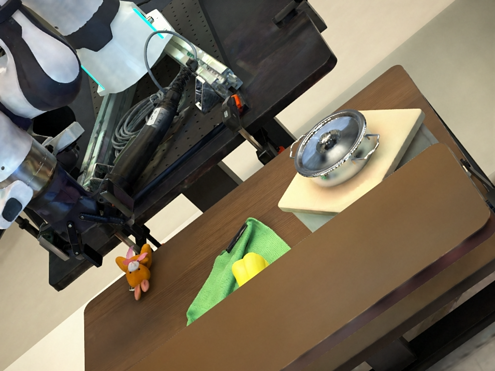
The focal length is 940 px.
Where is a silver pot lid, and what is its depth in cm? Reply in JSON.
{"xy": [326, 147], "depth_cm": 107.9}
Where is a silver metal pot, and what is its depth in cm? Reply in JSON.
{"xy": [344, 169], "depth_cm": 105.2}
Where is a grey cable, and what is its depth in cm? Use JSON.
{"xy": [165, 32], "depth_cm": 160.7}
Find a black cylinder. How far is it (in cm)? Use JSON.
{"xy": [136, 146], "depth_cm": 154.0}
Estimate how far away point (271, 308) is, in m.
0.980
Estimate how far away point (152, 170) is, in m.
1.558
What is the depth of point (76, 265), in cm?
154.8
